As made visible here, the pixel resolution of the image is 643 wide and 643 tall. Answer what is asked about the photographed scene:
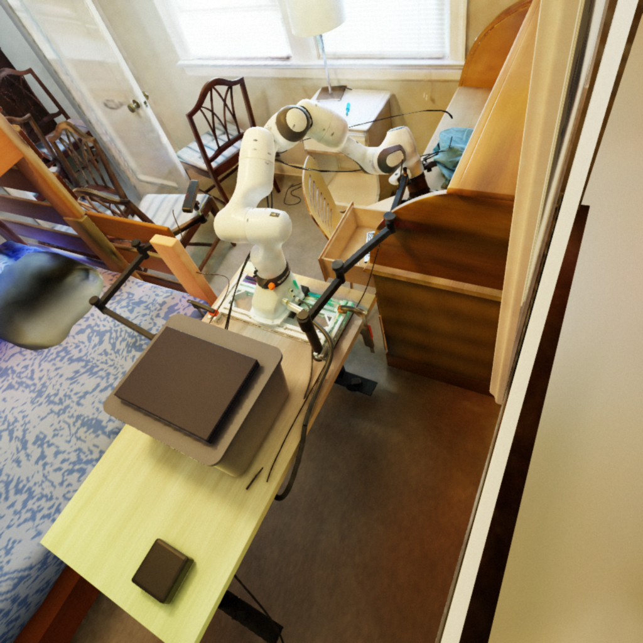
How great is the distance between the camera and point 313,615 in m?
1.76

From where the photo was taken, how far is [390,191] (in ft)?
9.59

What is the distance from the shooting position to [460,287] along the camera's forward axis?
5.056 ft

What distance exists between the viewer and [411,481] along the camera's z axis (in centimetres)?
196.5

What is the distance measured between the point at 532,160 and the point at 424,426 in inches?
73.31

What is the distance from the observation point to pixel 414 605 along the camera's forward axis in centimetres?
170.6

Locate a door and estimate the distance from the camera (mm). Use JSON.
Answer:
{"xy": [132, 105], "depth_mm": 2598}

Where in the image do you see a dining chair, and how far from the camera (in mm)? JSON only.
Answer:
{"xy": [206, 159], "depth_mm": 2777}

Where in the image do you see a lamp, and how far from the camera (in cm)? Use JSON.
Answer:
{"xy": [330, 17], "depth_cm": 216.0}

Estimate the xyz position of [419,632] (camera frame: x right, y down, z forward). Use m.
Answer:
(0.367, 1.161, 1.657)

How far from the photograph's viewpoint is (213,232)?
3250mm

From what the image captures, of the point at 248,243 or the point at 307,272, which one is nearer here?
the point at 307,272

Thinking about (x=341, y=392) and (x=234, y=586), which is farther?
(x=341, y=392)

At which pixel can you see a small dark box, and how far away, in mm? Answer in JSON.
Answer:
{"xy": [167, 569], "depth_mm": 1181}

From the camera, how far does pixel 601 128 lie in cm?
219.7

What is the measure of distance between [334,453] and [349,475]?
4.93 inches

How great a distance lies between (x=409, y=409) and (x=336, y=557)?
736 mm

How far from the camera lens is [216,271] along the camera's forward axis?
3.00m

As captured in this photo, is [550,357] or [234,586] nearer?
[234,586]

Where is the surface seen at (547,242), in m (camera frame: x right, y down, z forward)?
(1.292, -0.455, 2.536)

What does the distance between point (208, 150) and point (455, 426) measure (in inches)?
92.41
